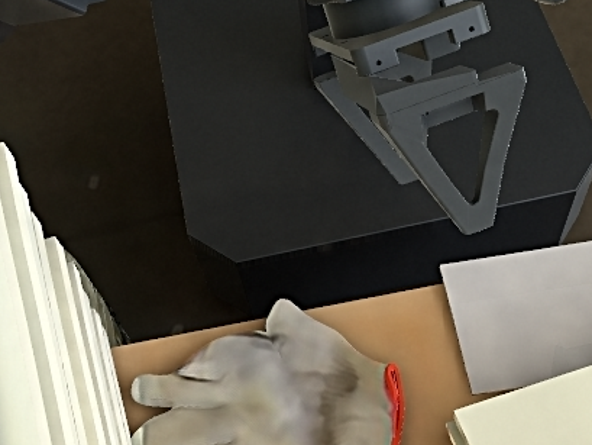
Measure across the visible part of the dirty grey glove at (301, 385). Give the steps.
Actual size ≈ 16.2 cm
Edges: (160, 406), (397, 371)
Size in pixels = √((397 - 160)² + (406 - 371)²) = 240 px
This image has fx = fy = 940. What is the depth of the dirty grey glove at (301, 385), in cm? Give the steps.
Distance from the camera = focal length · actual size / size in pixels = 940 · 16.2 / 240 = 63.5 cm
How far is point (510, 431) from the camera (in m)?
0.561
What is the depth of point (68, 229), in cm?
166.9
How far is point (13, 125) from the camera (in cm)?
180.9
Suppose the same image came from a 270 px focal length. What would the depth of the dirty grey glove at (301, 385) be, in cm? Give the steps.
Distance from the camera = focal length · actual size / size in pixels = 270 · 16.2 / 240 = 18.2 cm
